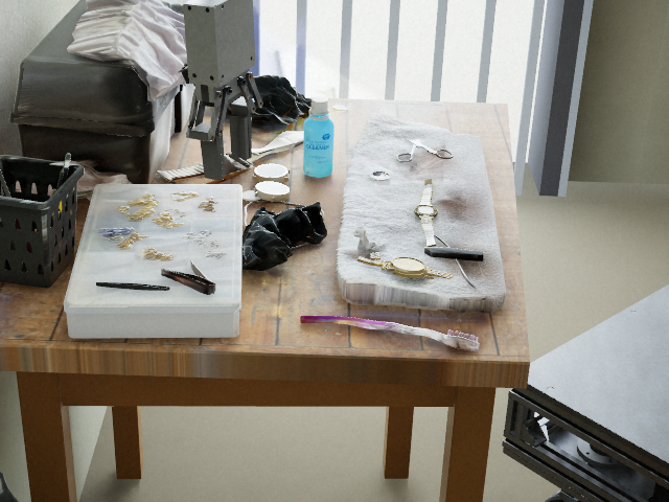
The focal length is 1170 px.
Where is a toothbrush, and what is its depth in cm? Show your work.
Location: (456, 339)
Edge pixels: (314, 315), (478, 343)
Apparent size = sqrt((478 - 314)^2 + (343 - 315)^2) = 166 px
Physical size: about 17.8 cm
Distance from the camera = focal length * physical size / apparent size = 1170 * 17.8 / 166 = 125.5 cm
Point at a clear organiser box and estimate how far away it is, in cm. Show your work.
Location: (208, 313)
Edge pixels: (74, 261), (241, 261)
Apparent size = 241 - 74 = 167 px
Physical size: about 18.1 cm
Distance from the camera = focal length * physical size / apparent size = 1170 * 18.1 / 167 = 126.8 cm
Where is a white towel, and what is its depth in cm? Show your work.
Location: (368, 196)
Edge pixels: (343, 207), (495, 218)
Apparent size = sqrt((495 - 343)^2 + (218 - 207)^2) = 152 px
Physical size: about 19.0 cm
Distance from the camera = focal length * physical size / apparent size = 1170 * 19.0 / 152 = 146.2 cm
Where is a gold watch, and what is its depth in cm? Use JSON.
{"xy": [423, 214], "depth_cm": 144.7}
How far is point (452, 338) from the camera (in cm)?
122.4
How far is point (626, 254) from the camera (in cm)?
290.6
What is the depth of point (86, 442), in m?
2.089
